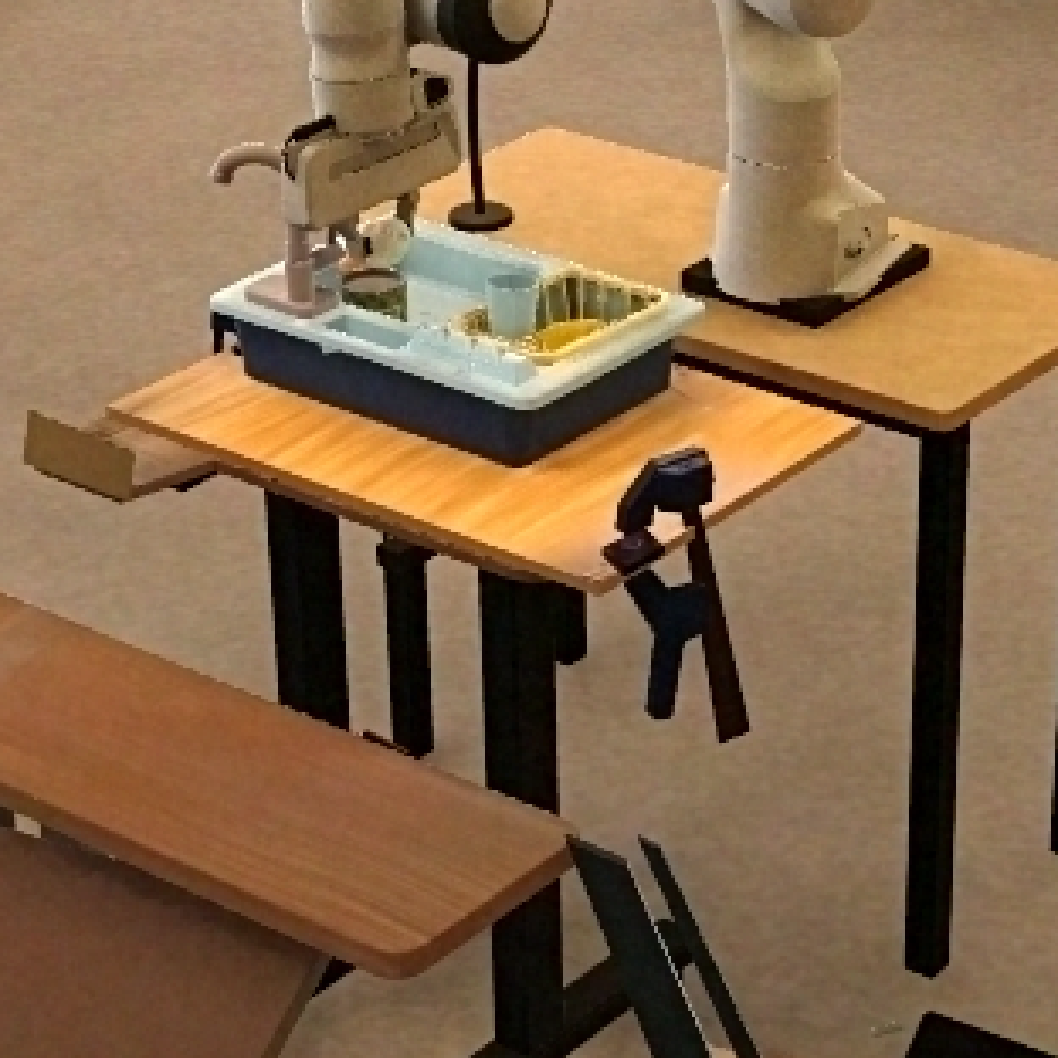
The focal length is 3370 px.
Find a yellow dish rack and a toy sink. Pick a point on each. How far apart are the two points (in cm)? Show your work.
Yellow dish rack: at (544, 361), depth: about 301.5 cm
Toy sink: at (391, 364), depth: about 304.9 cm
Difference in the image plane: about 13.8 cm
Depth difference = 304.9 - 301.5 = 3.4 cm
Distance = sqrt(difference in the image plane^2 + depth difference^2) = sqrt(13.8^2 + 3.4^2) = 14.2 cm
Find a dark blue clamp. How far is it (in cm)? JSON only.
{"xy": [679, 493], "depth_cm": 285.1}
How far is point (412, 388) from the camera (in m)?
3.057
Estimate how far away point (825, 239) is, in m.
3.343
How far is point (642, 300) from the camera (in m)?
3.151
